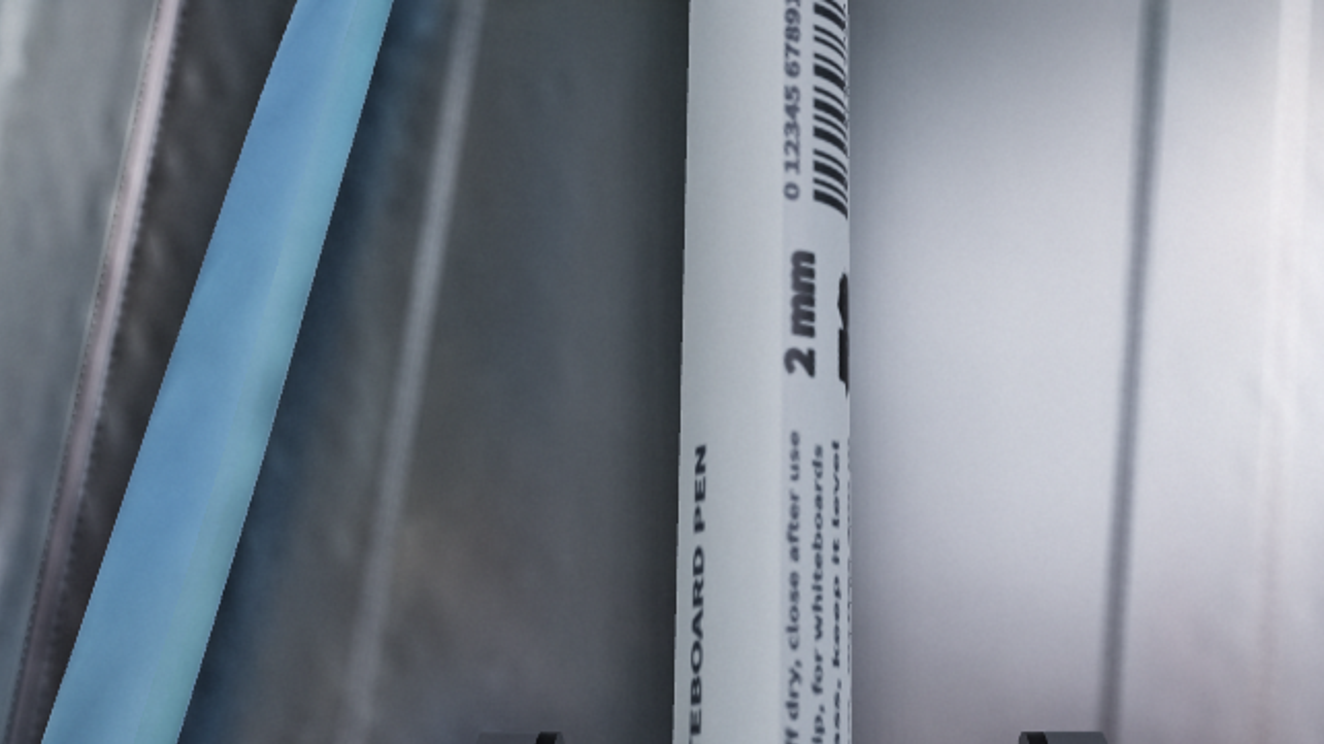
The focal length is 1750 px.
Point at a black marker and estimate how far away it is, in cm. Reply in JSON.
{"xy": [792, 254], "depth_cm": 17.2}
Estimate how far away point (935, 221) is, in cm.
19.1
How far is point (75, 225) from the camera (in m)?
0.186
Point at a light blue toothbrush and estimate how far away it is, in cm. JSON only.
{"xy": [318, 89], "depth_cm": 18.5}
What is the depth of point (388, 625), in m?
0.181
